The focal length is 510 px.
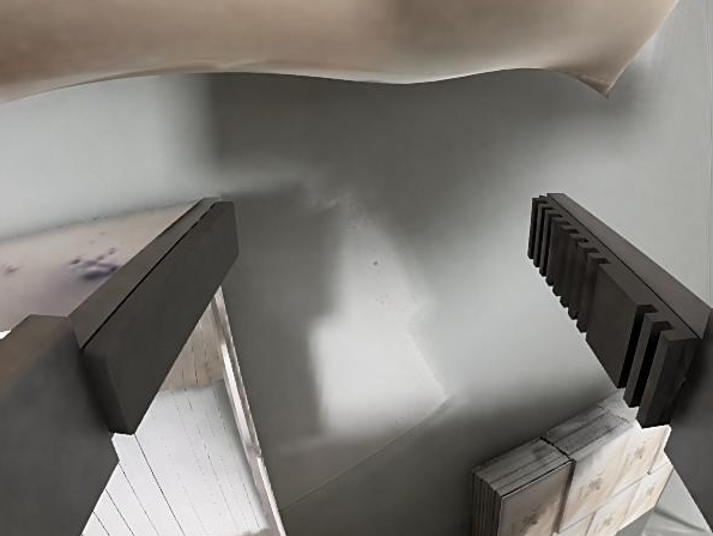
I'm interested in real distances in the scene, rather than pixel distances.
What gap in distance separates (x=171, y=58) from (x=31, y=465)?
66 millimetres

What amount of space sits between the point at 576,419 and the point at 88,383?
0.327 m

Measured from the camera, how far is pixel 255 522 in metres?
0.115

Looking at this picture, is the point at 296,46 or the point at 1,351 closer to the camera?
the point at 1,351

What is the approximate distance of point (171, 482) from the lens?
0.101 meters

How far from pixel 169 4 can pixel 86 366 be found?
0.154 feet

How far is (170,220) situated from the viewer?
15.4 centimetres

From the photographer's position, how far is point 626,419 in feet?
0.978

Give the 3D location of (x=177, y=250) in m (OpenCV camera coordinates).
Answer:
(-0.027, -0.002, 0.073)

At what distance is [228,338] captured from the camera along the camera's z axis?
122 millimetres

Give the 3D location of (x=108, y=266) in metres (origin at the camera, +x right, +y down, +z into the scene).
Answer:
(-0.067, 0.000, 0.128)

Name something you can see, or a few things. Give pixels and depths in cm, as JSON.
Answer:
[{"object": "card", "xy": [527, 512], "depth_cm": 29.0}]

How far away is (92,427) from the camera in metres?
0.049

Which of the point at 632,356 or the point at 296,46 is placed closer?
the point at 632,356

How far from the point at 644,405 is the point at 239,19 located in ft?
0.237

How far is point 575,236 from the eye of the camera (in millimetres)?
73

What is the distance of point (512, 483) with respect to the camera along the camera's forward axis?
277 millimetres
